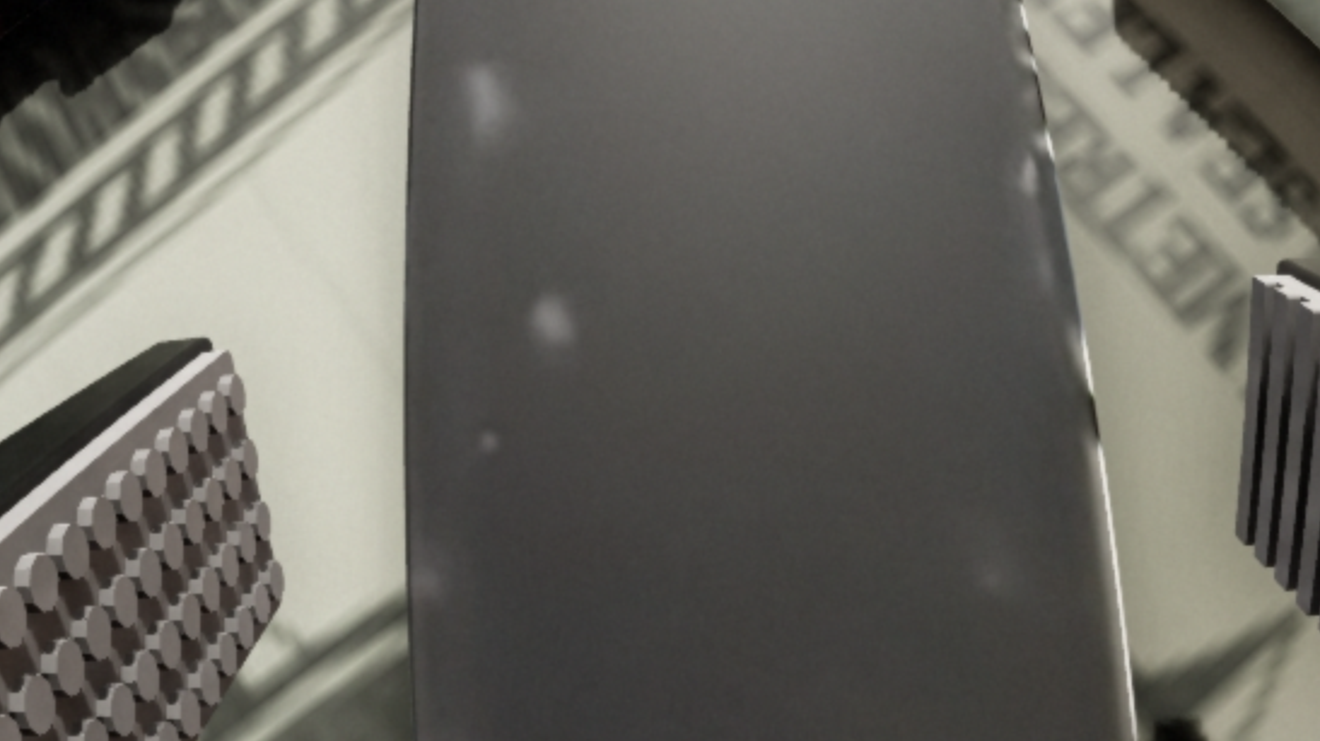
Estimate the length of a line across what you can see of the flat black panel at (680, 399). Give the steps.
Physical size ~ 6.7 cm
Edge pixels: (403, 418), (1090, 372)
Size in pixels = sqrt((1090 - 403)**2 + (418 - 372)**2) = 689 px
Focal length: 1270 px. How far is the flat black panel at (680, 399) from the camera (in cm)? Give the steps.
Distance from the camera = focal length * physical size / size in pixels = 1270 * 6.7 / 689 = 12.3 cm
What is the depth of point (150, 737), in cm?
7.2
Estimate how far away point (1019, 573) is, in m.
0.117
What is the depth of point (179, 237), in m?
0.132
